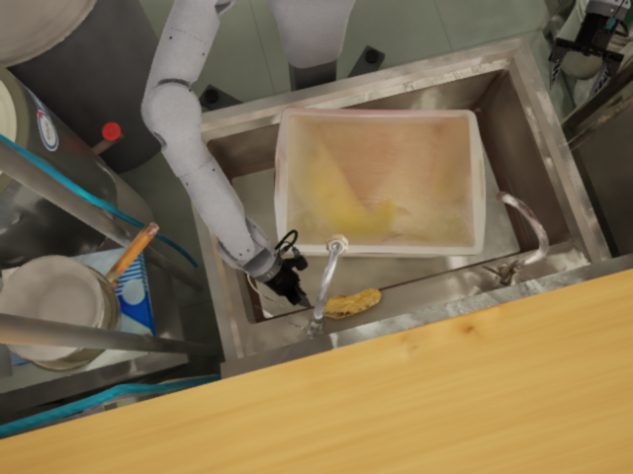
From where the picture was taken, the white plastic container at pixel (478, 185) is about 137 cm away.
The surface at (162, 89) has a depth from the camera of 101 cm.
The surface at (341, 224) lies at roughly 138 cm from the camera.
